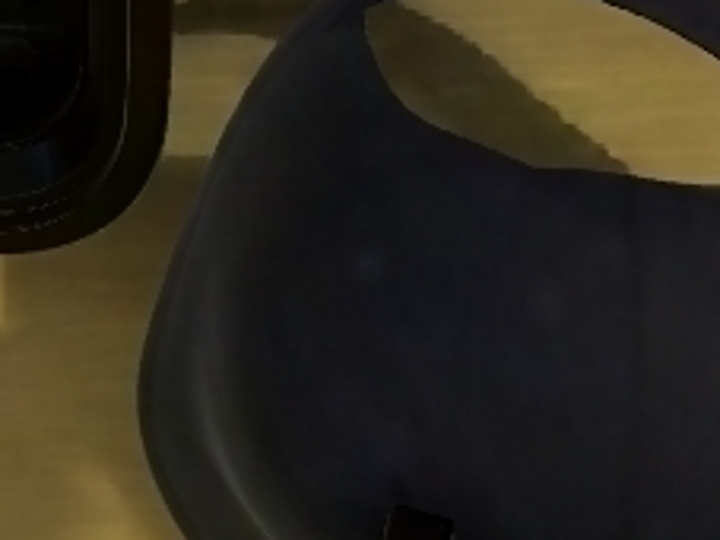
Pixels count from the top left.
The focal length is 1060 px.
Operator: Say whether the spot at column 562, row 115 is located less than 9cm from the camera that shot this. Yes or no?
Robot: no
Operator: Say whether the spot at column 42, row 474 is located less than 39cm from the camera that shot this. Yes or no?
Robot: yes
Operator: Say whether the spot at column 20, row 497 is located less than 70cm from the camera that shot this. Yes or no?
Robot: yes
Operator: Say whether the spot at column 455, row 535 is located less than 21cm from the camera that shot this. Yes or no?
Robot: yes
